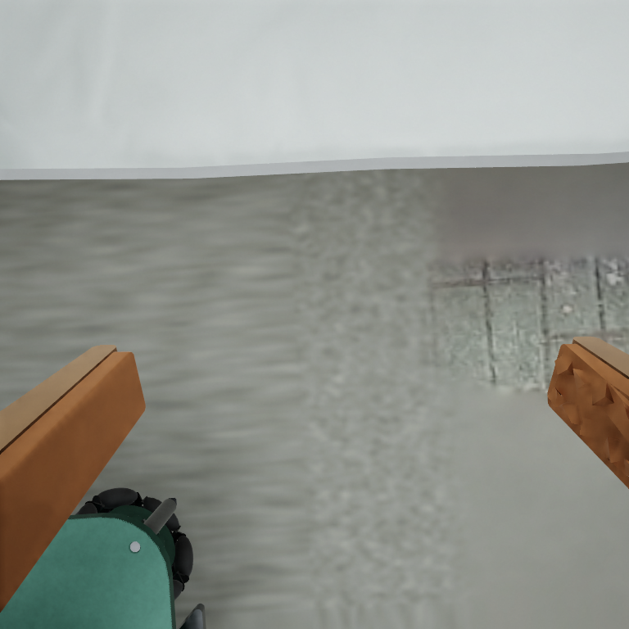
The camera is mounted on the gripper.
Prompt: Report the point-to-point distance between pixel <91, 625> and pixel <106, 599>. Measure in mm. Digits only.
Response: 31

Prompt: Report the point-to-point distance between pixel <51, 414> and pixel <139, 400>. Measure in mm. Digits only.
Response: 19

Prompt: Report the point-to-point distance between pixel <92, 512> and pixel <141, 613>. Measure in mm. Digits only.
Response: 170

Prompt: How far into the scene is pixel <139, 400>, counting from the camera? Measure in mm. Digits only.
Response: 66

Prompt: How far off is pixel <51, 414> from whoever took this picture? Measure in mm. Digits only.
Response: 47

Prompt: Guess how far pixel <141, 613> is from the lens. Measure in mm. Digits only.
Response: 392

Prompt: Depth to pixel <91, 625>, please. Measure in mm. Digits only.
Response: 392

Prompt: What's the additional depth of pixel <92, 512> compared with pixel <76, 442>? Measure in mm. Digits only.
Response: 455

